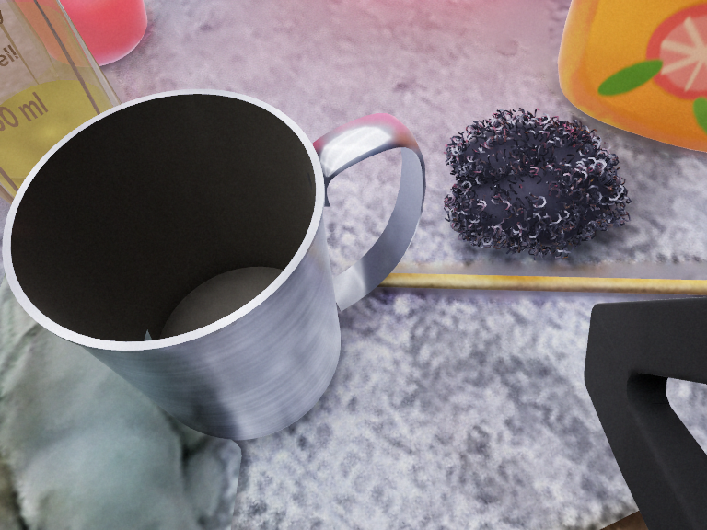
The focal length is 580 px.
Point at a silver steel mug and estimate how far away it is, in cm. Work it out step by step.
Location: (120, 260)
Edge pixels: (62, 138), (349, 305)
Apparent size = √((349 - 62)² + (305 - 138)²) = 332 px
Real size ≈ 11.2 cm
Depth = focal length × real size / apparent size = 580 × 11.2 / 332 = 19.6 cm
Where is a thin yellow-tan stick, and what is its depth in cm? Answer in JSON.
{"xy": [585, 286], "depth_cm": 22.4}
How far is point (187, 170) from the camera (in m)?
0.191
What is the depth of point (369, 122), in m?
0.160
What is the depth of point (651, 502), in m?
0.077
